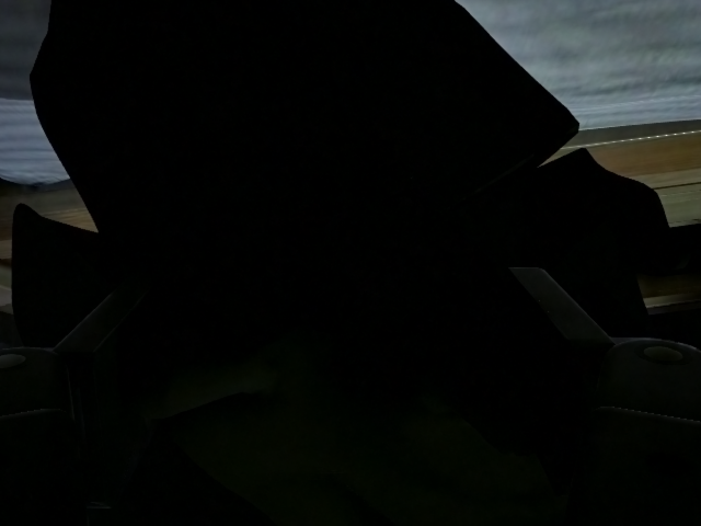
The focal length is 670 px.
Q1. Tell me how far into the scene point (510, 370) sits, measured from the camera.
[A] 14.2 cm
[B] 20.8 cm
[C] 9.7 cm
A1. C

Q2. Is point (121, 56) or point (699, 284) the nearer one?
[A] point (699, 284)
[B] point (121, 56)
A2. B

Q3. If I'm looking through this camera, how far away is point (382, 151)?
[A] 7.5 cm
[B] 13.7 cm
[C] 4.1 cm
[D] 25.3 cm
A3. B

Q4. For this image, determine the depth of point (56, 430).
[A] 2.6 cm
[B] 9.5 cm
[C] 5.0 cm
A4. C

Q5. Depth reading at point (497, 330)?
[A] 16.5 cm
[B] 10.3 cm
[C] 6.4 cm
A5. B

